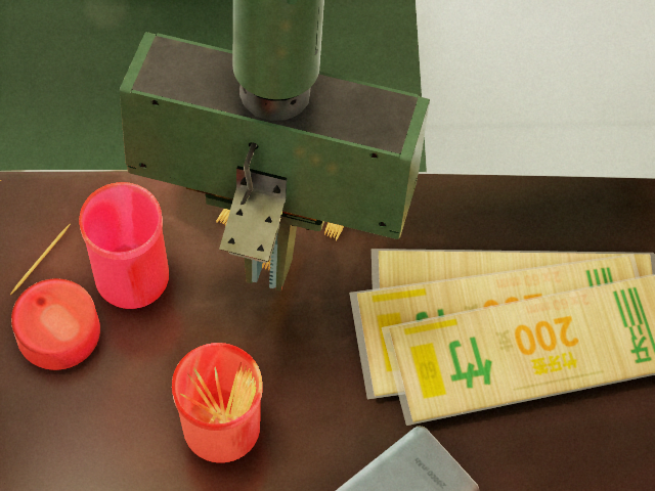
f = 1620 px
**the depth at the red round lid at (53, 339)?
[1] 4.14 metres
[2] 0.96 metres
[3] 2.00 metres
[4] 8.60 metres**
[2]

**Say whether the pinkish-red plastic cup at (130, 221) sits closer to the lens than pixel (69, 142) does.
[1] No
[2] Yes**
[2]

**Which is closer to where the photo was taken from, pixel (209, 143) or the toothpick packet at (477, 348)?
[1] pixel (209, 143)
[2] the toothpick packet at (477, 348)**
[1]

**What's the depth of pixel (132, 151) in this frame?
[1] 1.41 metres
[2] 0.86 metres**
[2]

